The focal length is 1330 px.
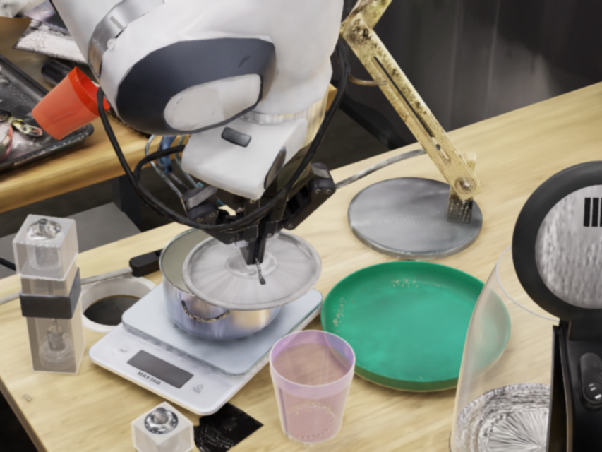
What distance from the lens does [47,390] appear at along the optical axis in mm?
1242

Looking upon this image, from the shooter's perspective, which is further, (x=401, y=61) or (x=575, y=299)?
(x=401, y=61)

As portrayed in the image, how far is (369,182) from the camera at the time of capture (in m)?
1.532

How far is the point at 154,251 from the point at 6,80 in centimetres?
59.6

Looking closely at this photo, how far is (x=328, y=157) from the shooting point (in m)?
3.030

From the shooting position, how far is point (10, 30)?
78.87 inches

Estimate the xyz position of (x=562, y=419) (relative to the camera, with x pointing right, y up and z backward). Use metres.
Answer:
(0.196, -0.145, -0.997)

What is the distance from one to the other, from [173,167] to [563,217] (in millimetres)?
2129

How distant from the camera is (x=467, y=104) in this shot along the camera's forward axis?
2794 millimetres

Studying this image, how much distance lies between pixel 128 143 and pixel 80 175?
82mm

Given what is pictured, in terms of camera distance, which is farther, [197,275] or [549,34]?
[549,34]

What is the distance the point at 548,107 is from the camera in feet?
5.492

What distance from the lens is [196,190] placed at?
106.9 cm

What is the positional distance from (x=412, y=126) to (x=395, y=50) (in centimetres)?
164.0

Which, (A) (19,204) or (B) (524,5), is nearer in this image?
(A) (19,204)

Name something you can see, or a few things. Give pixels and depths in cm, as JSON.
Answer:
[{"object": "pink cup", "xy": [320, 372], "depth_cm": 120.8}, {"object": "clear rectangular container", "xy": [51, 268], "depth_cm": 118.3}, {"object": "desk lamp", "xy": [449, 228], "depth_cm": 144.4}]

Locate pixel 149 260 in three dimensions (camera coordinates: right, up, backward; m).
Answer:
(-0.157, -0.035, -1.380)

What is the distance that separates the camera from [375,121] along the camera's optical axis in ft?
10.179
